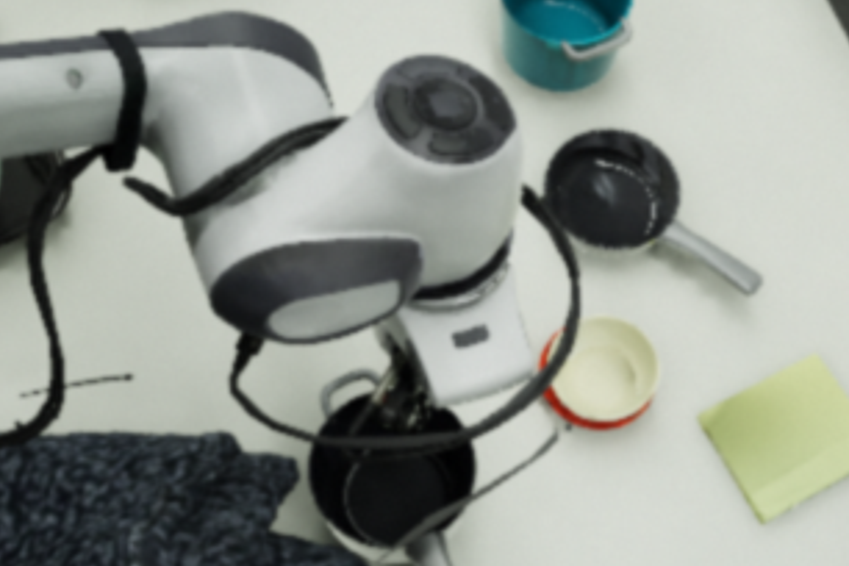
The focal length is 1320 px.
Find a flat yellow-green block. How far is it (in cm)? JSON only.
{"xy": [811, 442], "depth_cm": 105.1}
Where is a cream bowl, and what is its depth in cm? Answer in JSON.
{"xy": [611, 370], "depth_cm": 106.3}
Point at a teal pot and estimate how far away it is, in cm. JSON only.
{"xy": [581, 37], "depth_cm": 118.0}
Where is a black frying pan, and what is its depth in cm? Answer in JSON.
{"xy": [614, 212], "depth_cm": 111.9}
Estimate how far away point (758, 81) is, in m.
1.183
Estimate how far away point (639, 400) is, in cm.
103.6
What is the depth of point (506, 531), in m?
1.014
